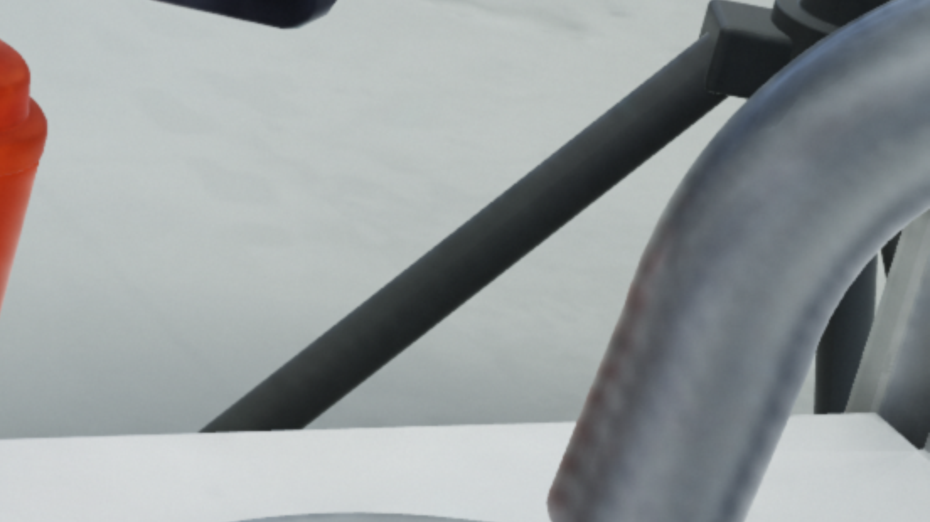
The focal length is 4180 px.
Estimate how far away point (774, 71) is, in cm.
102.7
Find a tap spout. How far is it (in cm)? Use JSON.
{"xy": [718, 364], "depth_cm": 41.1}
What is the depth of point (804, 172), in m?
0.40
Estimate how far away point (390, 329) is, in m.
1.05
